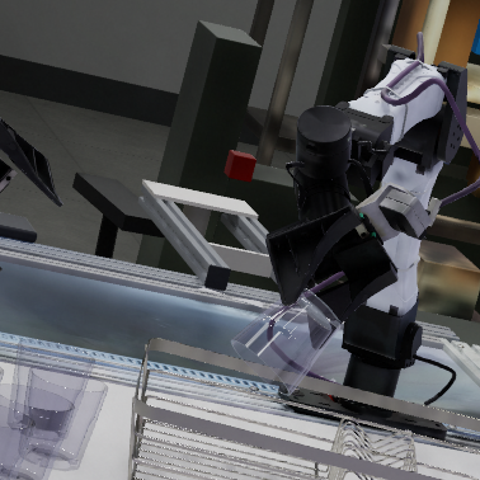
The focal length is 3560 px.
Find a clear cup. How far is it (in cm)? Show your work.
Position in the image: (277, 351)
Opposite edges: (264, 311), (314, 362)
Size in pixels = √((314 − 264)² + (362 − 311)²) = 71 px
True size ≈ 7.4 cm
Distance from the camera = focal length × true size / size in pixels = 3560 × 7.4 / 71 = 371.0 cm
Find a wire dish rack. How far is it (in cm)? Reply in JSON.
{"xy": [361, 465], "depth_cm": 357.7}
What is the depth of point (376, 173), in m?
3.829
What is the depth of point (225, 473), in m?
3.832
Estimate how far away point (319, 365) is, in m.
4.504
